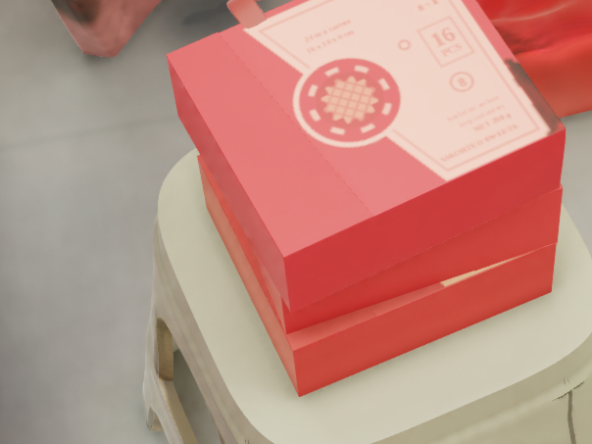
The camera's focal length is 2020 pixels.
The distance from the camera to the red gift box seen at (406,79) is 104.5cm.
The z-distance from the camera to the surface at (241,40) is 106.5cm.
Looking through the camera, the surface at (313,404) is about 114.4cm away.
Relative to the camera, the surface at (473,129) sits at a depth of 102.6cm.
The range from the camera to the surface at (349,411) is 114.0cm.
